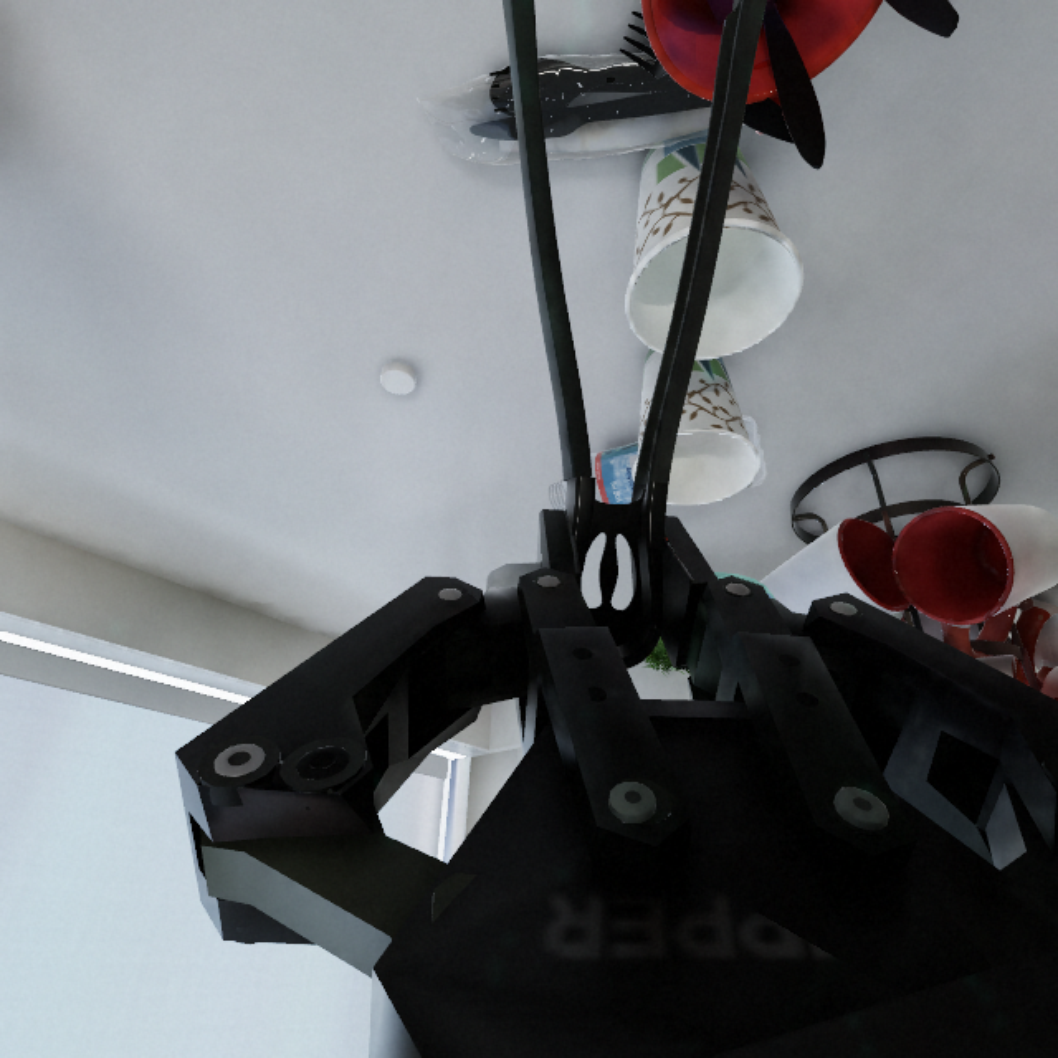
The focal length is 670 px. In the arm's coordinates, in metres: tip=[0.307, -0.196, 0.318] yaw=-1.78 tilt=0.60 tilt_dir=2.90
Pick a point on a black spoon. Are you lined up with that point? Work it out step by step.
Black spoon: at (787, 68)
Going straight down, the gripper lands at: (584, 9)
Gap right in the image ≈ 0.074 m
Gap up in the image ≈ 0.027 m, after correcting for the viewing angle (in raw pixels, the point is below the landing spot)
Image right, in the arm's axes = (cos(yaw), sin(yaw)) = (cos(-1.78), sin(-1.78)) = (-0.208, -0.978)
Image up, in the arm's axes = (-sin(yaw), cos(yaw)) = (0.978, -0.208)
Move = gap right · image right + gap up · image up = 0.074 · (-0.208, -0.978) + 0.027 · (0.978, -0.208) = (0.011, -0.078) m
Target = tip + move = (0.307, -0.196) + (0.011, -0.078) = (0.318, -0.274) m
Length of the move = √(0.011² + (-0.078)²) = 0.079 m
Lined up (within 0.02 m)? 0.079 ≥ 0.02, so no
